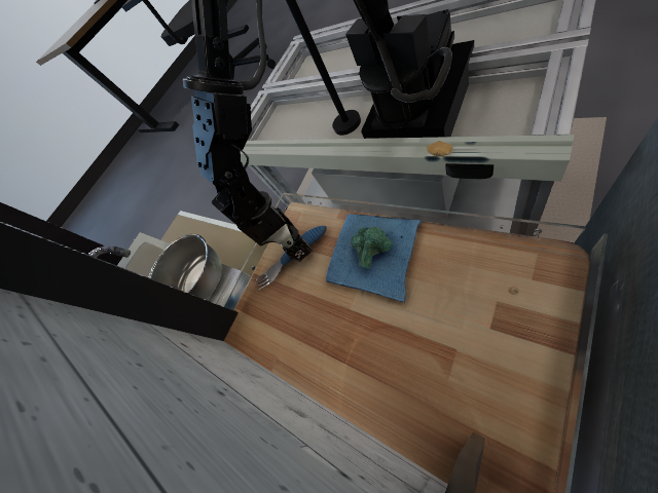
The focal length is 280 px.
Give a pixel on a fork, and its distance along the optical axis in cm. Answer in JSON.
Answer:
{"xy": [273, 271], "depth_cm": 42.5}

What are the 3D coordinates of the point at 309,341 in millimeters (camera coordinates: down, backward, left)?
(121, -353, 24)

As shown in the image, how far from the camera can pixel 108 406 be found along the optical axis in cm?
13.2

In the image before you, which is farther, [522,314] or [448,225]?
[448,225]

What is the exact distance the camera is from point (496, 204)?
670mm

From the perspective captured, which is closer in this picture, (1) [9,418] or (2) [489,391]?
(1) [9,418]

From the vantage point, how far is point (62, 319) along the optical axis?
212 millimetres

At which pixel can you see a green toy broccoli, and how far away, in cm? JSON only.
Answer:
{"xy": [376, 244], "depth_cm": 33.8}

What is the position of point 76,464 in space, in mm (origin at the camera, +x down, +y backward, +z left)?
(73, -93, 85)

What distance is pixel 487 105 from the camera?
45.5 centimetres

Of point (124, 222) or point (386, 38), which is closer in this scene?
point (386, 38)

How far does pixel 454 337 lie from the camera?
11.29 inches

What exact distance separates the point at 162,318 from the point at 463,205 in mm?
682

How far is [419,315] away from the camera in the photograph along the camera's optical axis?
311mm

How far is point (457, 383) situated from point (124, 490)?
0.872 ft

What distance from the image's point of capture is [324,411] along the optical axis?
0.288 metres

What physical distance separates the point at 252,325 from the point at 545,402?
0.339 meters

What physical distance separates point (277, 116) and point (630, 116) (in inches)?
40.41

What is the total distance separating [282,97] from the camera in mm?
722
